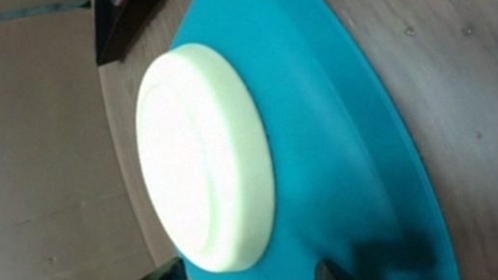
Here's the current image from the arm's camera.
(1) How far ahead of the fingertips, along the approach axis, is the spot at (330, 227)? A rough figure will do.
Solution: 0.02 m
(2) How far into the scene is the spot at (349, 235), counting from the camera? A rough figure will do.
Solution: 0.10 m
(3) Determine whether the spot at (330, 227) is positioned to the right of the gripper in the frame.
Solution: yep
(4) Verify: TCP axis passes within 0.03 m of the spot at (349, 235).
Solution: nope
